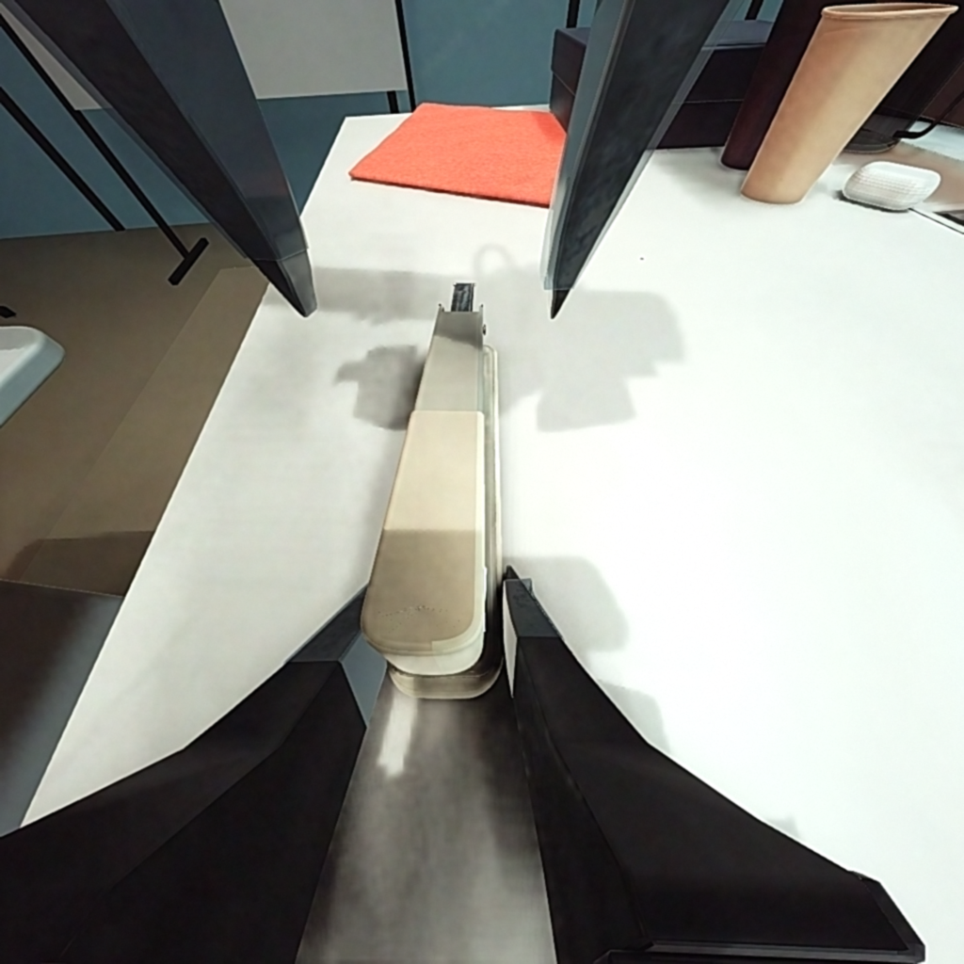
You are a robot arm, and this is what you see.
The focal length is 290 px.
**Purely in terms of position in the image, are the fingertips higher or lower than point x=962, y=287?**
Lower

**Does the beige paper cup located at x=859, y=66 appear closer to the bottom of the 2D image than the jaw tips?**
No

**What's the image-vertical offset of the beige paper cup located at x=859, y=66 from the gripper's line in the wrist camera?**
242 millimeters up

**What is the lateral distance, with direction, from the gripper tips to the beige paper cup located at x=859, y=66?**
276 millimeters right

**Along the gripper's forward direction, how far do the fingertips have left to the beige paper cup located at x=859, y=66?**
Roughly 241 millimeters

